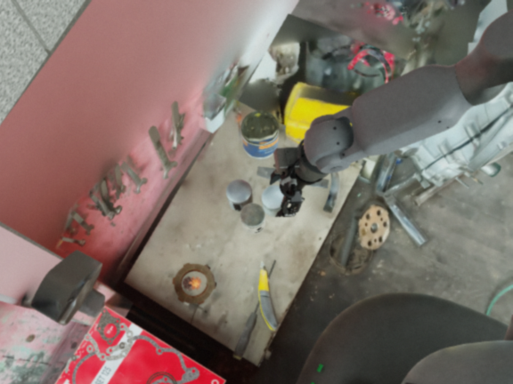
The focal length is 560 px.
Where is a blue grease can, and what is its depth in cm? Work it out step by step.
Location: (255, 136)
Opposite edges: (260, 110), (260, 159)
Size in pixels = 159 - 110 = 49 px
Physical size: about 12.1 cm
Distance from the camera = focal length * physical size / size in pixels = 560 * 12.1 / 49 = 138.3 cm
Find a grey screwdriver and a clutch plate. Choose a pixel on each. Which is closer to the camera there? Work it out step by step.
Grey screwdriver: at (238, 354), depth: about 120.2 cm
Clutch plate: at (372, 233), depth: about 138.1 cm
Depths: 120.2 < 138.1
Closer: grey screwdriver
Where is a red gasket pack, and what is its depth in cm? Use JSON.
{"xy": [124, 373], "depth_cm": 114.6}
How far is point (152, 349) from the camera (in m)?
1.155
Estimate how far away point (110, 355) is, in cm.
115.8
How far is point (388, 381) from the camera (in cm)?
104.6
